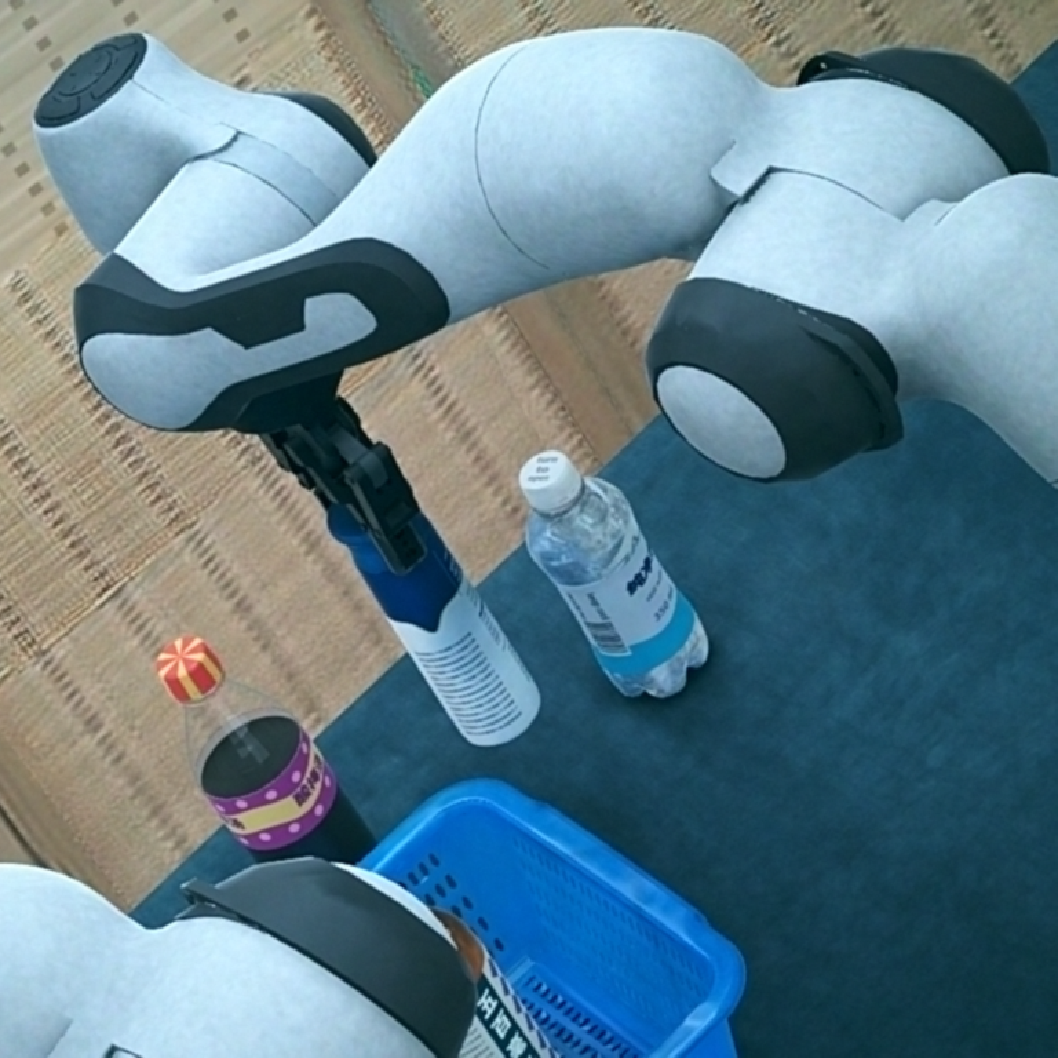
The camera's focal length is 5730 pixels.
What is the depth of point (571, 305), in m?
3.94
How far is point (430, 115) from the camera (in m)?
2.61
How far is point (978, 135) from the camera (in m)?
2.50
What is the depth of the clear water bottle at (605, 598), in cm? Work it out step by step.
True size ≈ 5.4 cm
Endpoints: (576, 617), (659, 564)
Size in pixels = √((659 − 576)² + (617 − 564)²) = 98 px
Distance = focal length × true size / size in pixels = 5730 × 5.4 / 98 = 315.7 cm
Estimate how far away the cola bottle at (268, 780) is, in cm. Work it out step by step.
True size ≈ 6.3 cm
Endpoints: (220, 815), (316, 746)
Size in pixels = √((316 − 220)² + (815 − 746)²) = 118 px
Distance = focal length × true size / size in pixels = 5730 × 6.3 / 118 = 305.9 cm
